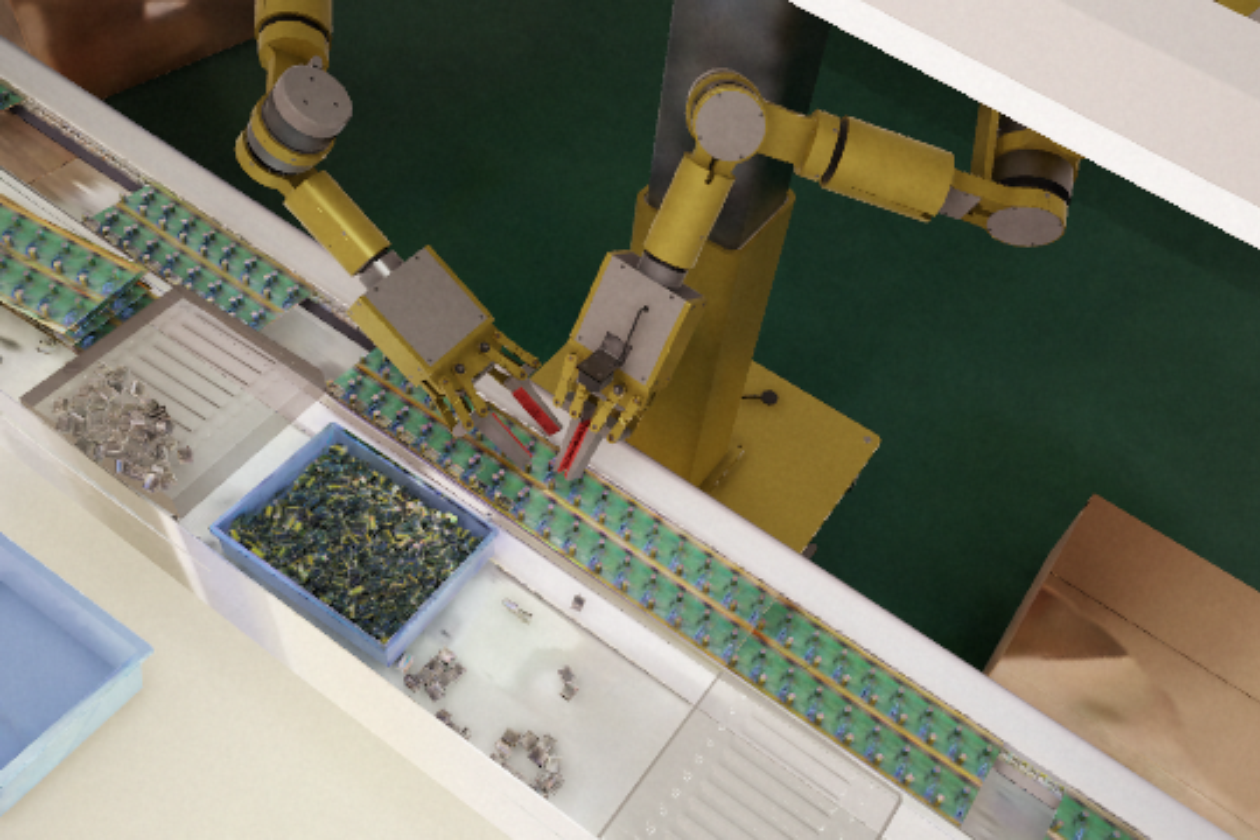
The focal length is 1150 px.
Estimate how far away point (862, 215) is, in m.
2.56
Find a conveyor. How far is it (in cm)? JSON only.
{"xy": [607, 463], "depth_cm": 114.4}
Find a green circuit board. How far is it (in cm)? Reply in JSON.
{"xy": [136, 222], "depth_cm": 123.4}
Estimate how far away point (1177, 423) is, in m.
2.34
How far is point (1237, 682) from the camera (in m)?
1.76
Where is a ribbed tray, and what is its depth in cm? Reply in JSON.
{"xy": [164, 351], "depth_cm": 109.7}
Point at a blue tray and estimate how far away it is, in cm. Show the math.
Position in the image: (311, 451)
Edge pixels: (268, 475), (448, 601)
Apparent size = √((448 − 268)² + (601 − 475)²) = 220 px
Real size ≈ 19.9 cm
Depth = focal length × real size / apparent size = 1150 × 19.9 / 220 = 104.0 cm
